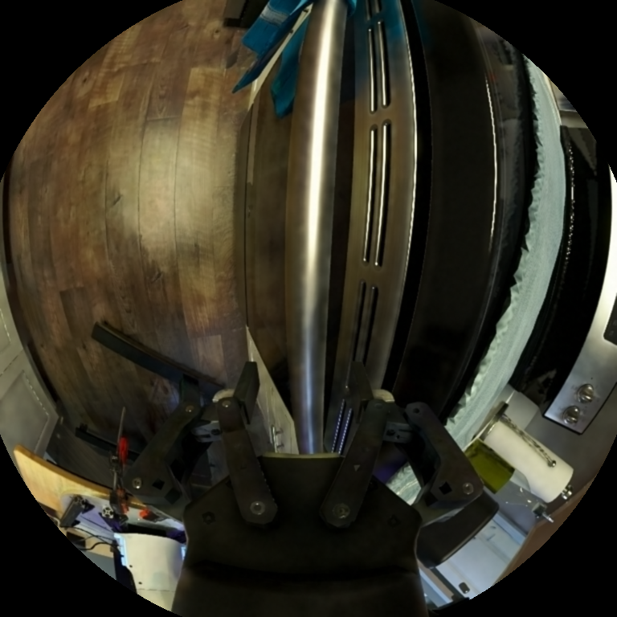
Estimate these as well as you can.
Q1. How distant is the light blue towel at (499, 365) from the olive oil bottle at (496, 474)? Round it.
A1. Straight line: 37 cm.

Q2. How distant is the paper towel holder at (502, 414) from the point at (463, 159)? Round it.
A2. Straight line: 59 cm.

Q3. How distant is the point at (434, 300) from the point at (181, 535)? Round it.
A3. Straight line: 73 cm.

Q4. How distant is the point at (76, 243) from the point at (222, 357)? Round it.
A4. Straight line: 87 cm.

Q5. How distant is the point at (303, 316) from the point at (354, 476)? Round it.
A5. Straight line: 9 cm.

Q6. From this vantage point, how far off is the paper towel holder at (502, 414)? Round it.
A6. Approximately 37 cm.

